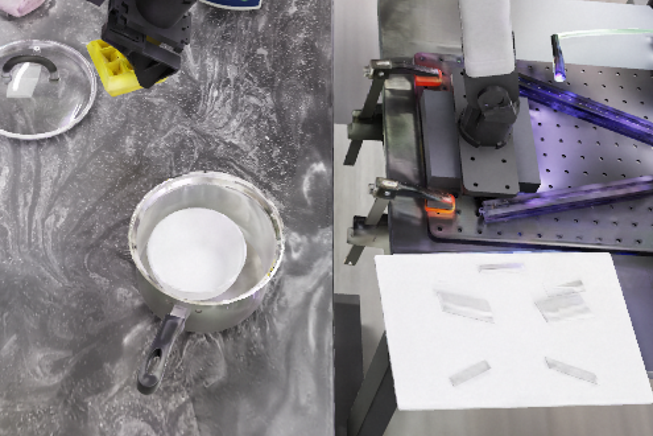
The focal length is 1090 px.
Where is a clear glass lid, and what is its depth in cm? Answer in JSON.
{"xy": [56, 97], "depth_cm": 143.0}
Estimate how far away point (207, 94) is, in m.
1.488
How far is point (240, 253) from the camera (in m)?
1.295
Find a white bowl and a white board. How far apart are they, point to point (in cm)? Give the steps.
White bowl: pixel (199, 258), depth ≈ 132.9 cm
White board: pixel (468, 357), depth ≈ 125.5 cm
Offset across the image ≈ 33.0 cm
Depth offset = 132.9 - 125.5 = 7.4 cm
Distance = sqrt(offset across the image^2 + depth offset^2) = sqrt(33.0^2 + 7.4^2) = 33.8 cm
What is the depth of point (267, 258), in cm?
131.3
